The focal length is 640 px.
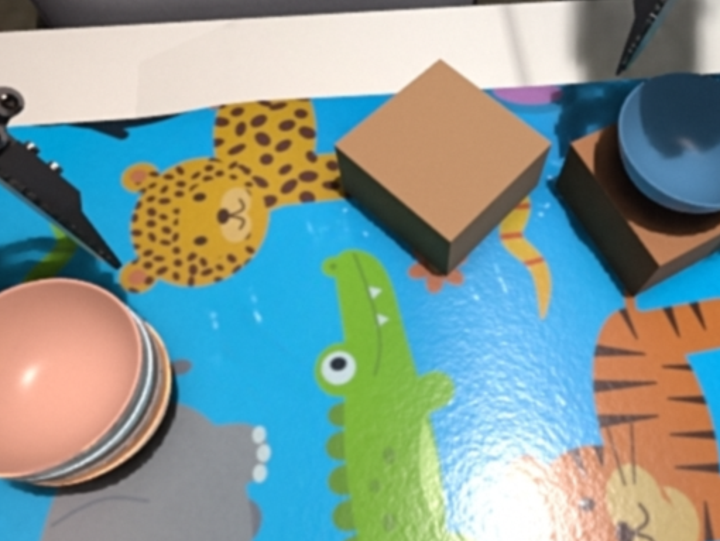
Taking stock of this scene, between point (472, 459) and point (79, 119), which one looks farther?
point (79, 119)

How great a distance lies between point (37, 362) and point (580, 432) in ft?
0.830

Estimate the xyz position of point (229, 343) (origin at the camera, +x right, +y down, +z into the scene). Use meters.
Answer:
(-0.063, 0.037, 0.346)

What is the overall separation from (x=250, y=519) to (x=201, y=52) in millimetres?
549

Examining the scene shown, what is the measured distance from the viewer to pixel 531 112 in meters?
0.391

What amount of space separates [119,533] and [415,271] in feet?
0.606

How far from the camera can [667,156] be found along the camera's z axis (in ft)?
1.029

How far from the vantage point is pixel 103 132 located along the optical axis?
0.408 m

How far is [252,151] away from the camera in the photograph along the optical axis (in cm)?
39.3

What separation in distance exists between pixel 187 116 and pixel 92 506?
0.221 m

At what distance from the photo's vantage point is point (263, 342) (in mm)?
344

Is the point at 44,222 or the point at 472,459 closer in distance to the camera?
the point at 472,459

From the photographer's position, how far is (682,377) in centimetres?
31.5

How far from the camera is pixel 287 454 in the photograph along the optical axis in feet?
1.052

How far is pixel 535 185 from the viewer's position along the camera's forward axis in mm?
362

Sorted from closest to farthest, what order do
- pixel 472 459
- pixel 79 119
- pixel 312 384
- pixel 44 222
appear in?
pixel 472 459
pixel 312 384
pixel 44 222
pixel 79 119

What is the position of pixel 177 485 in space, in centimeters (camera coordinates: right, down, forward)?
(-8.1, 10.0, 32.0)
